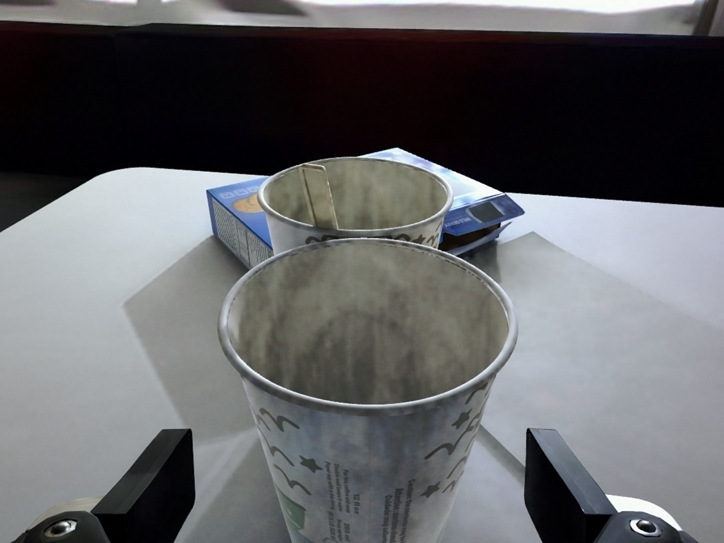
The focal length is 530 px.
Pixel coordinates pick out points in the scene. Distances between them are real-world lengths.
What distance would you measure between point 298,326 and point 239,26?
3.813 feet

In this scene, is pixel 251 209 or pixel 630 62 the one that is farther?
pixel 630 62

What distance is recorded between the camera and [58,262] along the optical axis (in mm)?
410

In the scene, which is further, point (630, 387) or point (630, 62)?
point (630, 62)

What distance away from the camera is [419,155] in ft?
3.546

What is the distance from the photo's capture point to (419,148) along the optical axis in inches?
42.38

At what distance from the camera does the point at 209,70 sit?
1.100 metres

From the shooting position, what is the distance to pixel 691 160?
995mm

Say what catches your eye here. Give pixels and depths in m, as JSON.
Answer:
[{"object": "wooden stirrer", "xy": [313, 193], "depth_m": 0.190}, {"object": "paper coffee cup", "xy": [322, 351], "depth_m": 0.213}]

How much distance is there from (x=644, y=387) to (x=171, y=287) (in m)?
0.310

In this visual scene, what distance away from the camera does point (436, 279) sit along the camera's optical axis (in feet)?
0.638

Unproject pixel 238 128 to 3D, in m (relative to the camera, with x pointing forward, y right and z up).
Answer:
(1.130, -0.265, 0.307)

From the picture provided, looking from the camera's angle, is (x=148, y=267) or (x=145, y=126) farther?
(x=145, y=126)

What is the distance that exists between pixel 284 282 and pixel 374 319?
0.136 ft

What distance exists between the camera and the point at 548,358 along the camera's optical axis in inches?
12.25

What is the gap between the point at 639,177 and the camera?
3.351ft

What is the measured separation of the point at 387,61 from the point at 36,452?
94.7cm

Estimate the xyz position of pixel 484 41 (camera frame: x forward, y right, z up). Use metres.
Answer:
(0.994, 0.232, 0.437)
